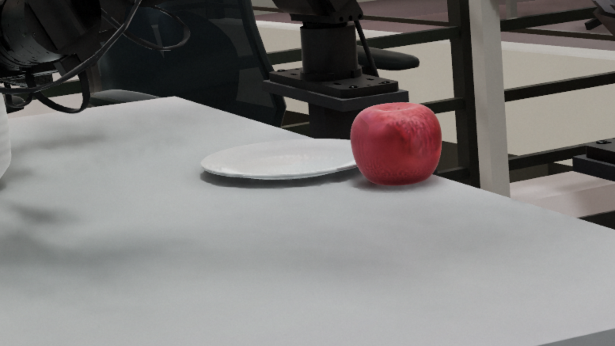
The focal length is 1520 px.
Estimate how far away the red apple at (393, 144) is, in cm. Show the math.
Physical size ≈ 7.2 cm
Endpoints: (350, 144), (441, 144)
Apparent size = 441 − 350 = 91 px
Distance from the camera = focal length × physical size ÷ apparent size = 1520 × 7.2 ÷ 91 = 120.3 cm
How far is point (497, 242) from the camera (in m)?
1.01
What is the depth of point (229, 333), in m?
0.86
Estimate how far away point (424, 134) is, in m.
1.19
